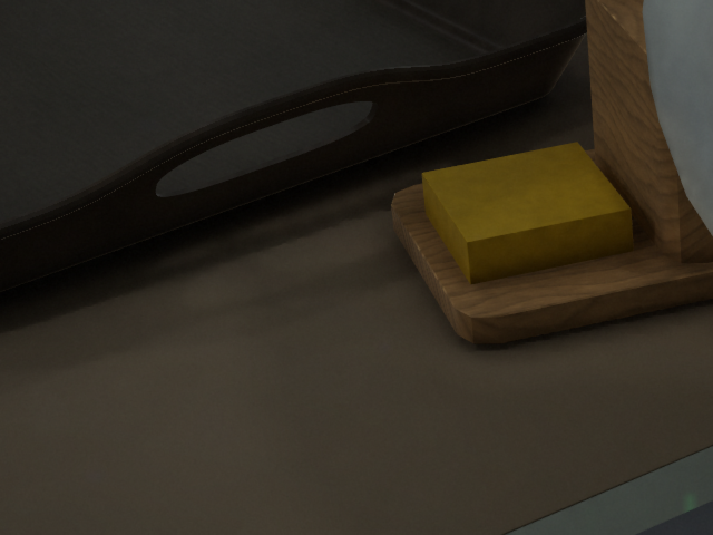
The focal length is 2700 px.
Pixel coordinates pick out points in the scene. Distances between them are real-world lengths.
As the crow flies, pixel (94,476) to pixel (516,506) is 11.7cm.
Pixel (94,476) sits 73.1cm from the camera.
The camera depth at pixel (574,425) is 73.0cm.
The camera is separated from pixel (411,76) by 84.8cm.
The camera depth at pixel (516,506) is 69.8cm.
